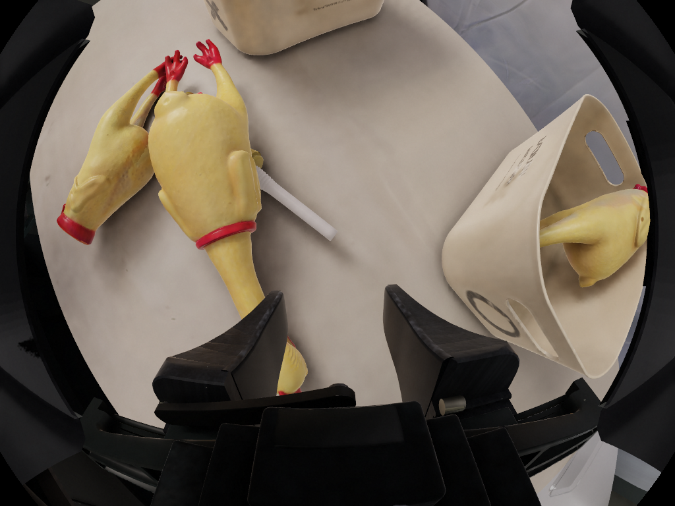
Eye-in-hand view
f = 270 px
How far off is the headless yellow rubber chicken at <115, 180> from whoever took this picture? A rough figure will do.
0.18 metres
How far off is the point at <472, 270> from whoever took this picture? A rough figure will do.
0.20 metres
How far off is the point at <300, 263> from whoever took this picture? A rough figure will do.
0.25 metres
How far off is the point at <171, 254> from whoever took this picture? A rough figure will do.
0.24 metres
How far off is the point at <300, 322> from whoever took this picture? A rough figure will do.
0.25 metres
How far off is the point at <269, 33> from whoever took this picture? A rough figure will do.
0.22 metres
